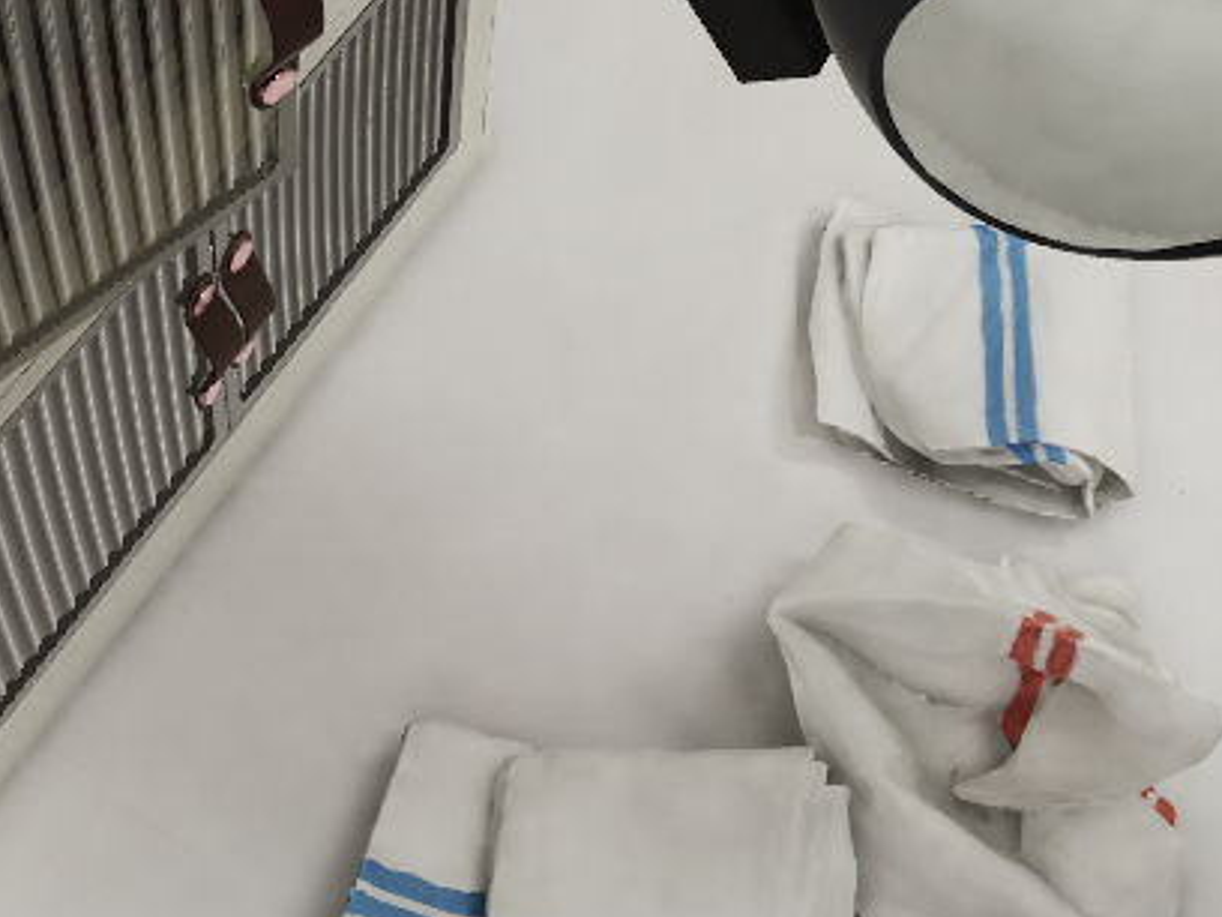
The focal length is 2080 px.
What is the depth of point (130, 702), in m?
0.934
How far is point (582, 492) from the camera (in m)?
1.016
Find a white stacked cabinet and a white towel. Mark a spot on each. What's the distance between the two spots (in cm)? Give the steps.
White stacked cabinet: at (88, 442), depth ≈ 83.2 cm
White towel: at (1058, 831), depth ≈ 90.4 cm
Difference across the image ≈ 44.1 cm
Depth difference = 90.4 − 83.2 = 7.2 cm
Total distance = √(difference across the image² + depth difference²) = √(44.1² + 7.2²) = 44.7 cm
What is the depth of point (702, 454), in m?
1.035
